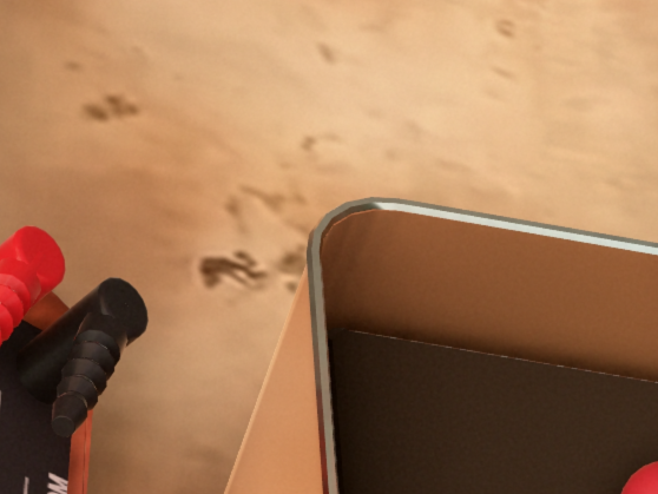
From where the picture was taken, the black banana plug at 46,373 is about 439 mm away.
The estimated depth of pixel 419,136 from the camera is 566 mm.
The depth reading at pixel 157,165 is 541 mm.
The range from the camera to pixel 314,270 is 422 mm.
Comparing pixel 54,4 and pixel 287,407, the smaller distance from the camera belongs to pixel 287,407.
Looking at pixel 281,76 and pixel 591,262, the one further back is pixel 281,76.
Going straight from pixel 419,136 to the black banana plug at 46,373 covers 150 mm.
